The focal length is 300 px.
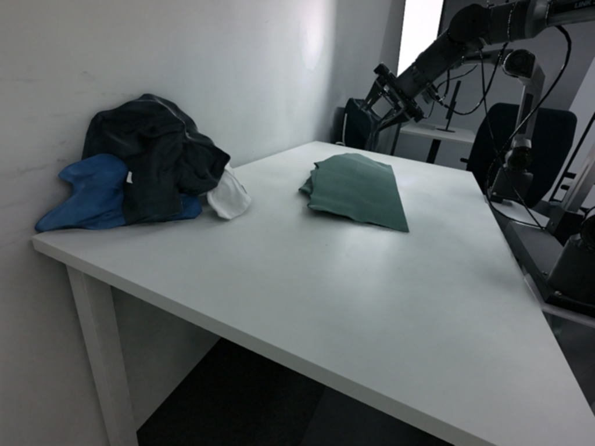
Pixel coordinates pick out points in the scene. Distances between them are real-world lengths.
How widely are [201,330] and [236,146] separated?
0.679m

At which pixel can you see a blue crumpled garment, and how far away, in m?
[88,203], 0.525 m

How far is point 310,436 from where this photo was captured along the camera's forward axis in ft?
3.156

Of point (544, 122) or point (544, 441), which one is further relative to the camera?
point (544, 122)

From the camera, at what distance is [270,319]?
0.390 metres

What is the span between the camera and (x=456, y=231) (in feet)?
2.411

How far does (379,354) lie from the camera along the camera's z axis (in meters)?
0.359

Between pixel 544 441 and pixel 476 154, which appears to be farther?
pixel 476 154

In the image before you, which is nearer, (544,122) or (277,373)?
(277,373)

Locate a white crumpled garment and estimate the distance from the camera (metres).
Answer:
(229,189), 0.673 metres

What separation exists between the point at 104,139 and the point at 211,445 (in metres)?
0.909

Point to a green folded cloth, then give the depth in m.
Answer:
[379, 202], 0.820 m

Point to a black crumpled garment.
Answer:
(178,159)

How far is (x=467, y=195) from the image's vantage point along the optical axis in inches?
40.67

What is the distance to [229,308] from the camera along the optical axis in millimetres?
398

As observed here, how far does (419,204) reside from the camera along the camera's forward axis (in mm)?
884

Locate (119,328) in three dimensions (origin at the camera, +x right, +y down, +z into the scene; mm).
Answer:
(-440, 263, 739)

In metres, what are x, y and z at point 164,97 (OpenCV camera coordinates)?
(-0.300, -0.284, 0.673)

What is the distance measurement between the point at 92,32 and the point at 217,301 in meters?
0.498

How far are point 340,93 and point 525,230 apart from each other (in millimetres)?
1472

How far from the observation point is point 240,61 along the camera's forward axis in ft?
2.916
